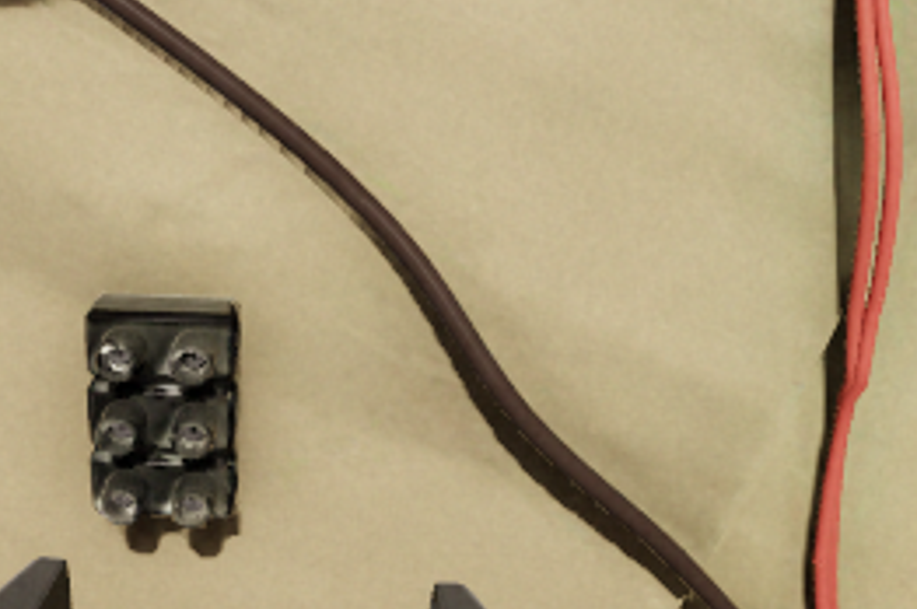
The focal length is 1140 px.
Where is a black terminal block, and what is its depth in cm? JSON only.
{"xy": [180, 348], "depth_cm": 14.7}
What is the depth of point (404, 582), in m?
0.175
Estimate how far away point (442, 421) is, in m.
0.167
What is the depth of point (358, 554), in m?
0.174
